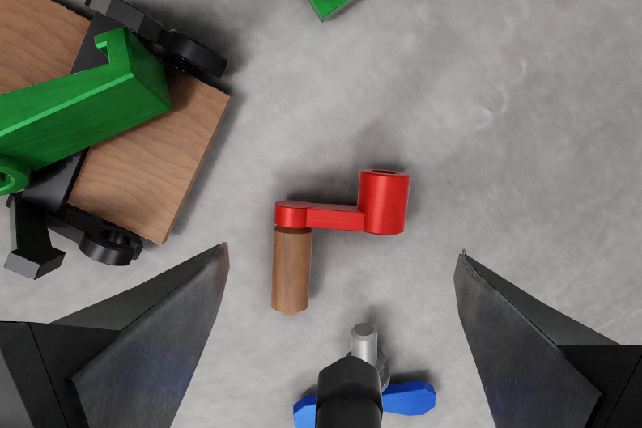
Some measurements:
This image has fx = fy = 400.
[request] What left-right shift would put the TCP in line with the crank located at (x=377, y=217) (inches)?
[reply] It comes to 0.6 in to the right.
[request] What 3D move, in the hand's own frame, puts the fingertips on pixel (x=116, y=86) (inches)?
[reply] The TCP reaches pixel (x=116, y=86) after a tool-frame translation of 2.8 in to the left, 2.2 in up and 0.8 in forward.
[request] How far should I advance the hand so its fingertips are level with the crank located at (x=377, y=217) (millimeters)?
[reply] I'd say 33 mm.
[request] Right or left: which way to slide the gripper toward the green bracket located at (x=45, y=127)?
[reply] Left, judging by the image.
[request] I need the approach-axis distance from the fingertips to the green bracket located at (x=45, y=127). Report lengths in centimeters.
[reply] About 1.7 cm.
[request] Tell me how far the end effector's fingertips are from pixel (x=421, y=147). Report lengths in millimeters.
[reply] 76 mm from the fingertips.
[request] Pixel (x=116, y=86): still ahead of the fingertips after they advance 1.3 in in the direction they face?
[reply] no
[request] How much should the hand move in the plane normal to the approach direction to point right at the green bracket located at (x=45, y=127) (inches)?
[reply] Go 3.8 in to the left and 1.7 in up.
